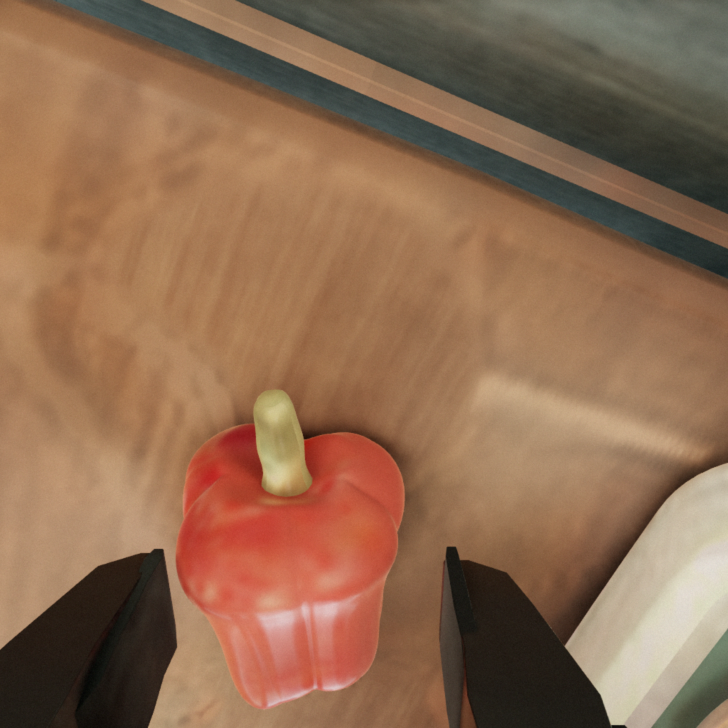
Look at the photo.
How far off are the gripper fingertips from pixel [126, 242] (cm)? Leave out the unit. 8.1
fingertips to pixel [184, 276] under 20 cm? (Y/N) Y
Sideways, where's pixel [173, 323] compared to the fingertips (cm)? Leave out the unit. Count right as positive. -3.2
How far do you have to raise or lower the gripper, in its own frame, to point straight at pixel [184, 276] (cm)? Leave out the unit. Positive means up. 5.3
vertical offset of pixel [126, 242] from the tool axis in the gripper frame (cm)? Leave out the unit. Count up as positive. 6.0
